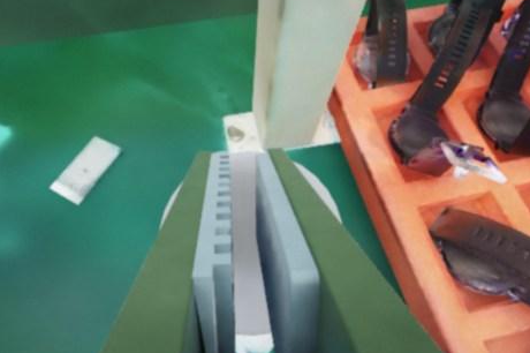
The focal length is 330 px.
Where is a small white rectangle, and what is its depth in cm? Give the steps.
Position in the image: (93, 164)
Edge pixels: (64, 195), (108, 142)
Span in pixels = √((108 - 64)² + (195 - 142)²) = 69 px
Real span ≈ 5.0 cm
Distance = focal length · real span / span in pixels = 330 · 5.0 / 69 = 23.9 cm
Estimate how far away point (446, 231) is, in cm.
19.6
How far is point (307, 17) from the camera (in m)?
0.148
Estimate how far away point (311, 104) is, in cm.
20.7
